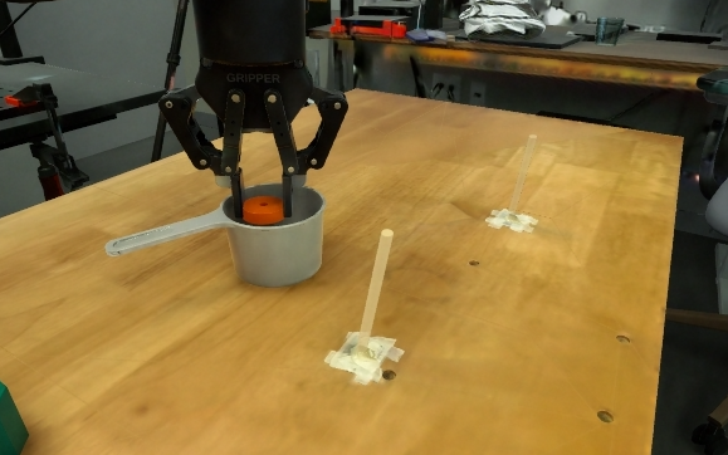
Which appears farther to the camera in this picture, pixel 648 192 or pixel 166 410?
pixel 648 192

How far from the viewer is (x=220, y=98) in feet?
1.19

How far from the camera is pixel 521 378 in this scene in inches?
12.66

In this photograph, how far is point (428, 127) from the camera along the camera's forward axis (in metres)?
0.81

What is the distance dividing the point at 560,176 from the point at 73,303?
545 millimetres

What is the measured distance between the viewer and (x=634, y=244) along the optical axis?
1.565 ft

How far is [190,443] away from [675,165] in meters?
0.68

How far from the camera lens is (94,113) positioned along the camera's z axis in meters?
0.69

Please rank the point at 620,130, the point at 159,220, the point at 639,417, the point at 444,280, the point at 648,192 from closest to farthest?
the point at 639,417 < the point at 444,280 < the point at 159,220 < the point at 648,192 < the point at 620,130

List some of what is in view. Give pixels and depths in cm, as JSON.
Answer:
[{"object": "peg", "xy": [385, 245], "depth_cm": 29.3}, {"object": "orange disc", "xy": [260, 210], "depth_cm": 40.3}, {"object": "gray pot", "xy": [264, 260], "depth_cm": 39.3}]

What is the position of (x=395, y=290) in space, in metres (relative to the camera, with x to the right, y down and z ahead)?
(0.026, 0.052, 0.407)

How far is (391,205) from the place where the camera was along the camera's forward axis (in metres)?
0.55

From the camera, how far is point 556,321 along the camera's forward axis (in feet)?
1.23

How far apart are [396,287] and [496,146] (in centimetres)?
39.4

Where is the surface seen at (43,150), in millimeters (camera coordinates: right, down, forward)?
(-420, -101, 658)

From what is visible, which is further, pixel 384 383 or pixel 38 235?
pixel 38 235

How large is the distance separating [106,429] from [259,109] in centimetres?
22.9

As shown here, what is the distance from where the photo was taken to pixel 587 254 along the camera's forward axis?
18.10 inches
